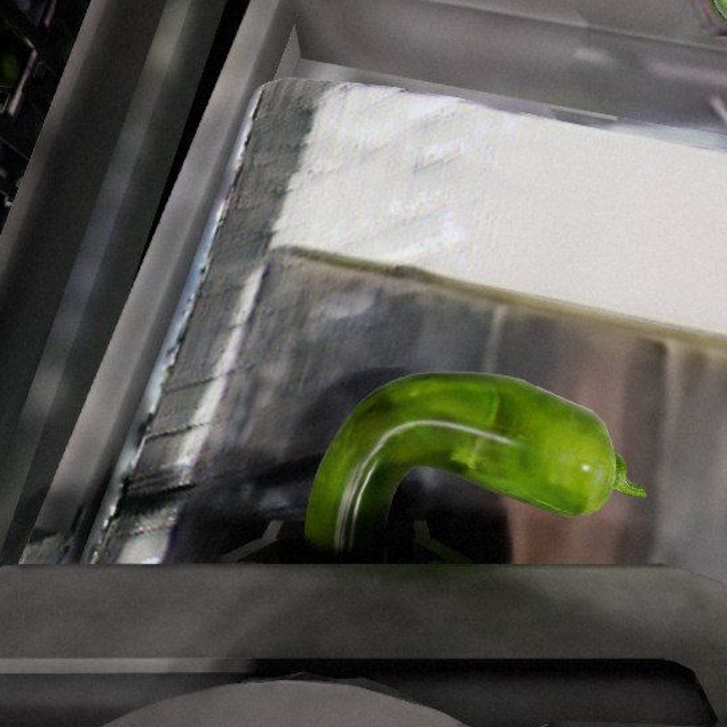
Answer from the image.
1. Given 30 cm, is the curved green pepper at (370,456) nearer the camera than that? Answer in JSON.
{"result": true}
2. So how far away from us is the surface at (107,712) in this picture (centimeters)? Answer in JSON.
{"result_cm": 8.8}
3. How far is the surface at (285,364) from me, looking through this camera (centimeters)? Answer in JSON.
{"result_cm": 24.8}
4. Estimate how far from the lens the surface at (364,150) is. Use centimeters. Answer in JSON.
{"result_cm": 27.2}
